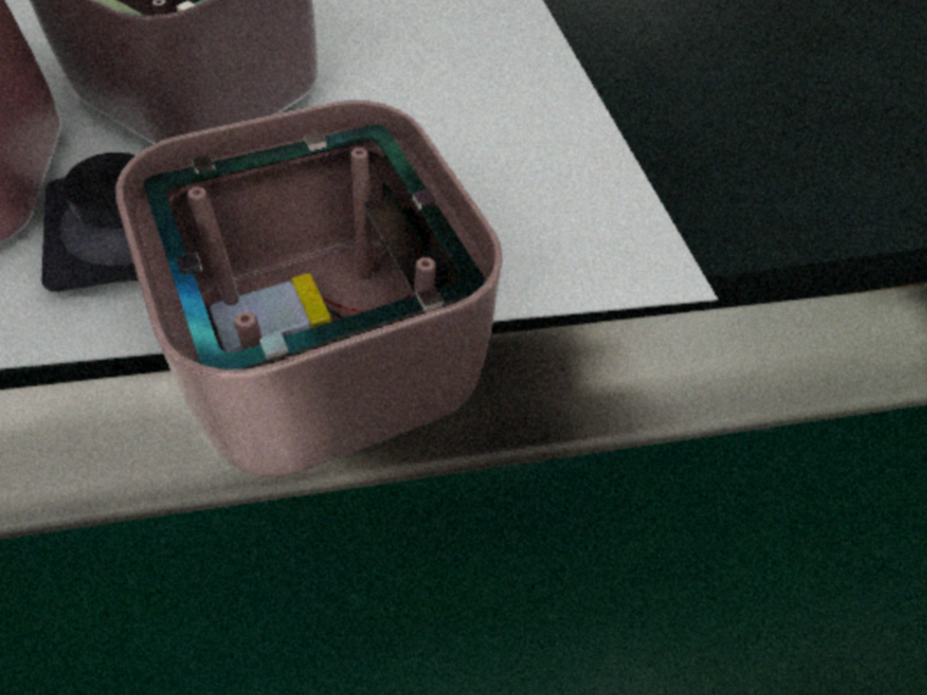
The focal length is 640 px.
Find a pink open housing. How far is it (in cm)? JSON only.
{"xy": [343, 209], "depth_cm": 21.7}
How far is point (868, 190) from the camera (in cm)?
26.8
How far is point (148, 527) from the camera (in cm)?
17.6
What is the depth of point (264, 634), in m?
0.16
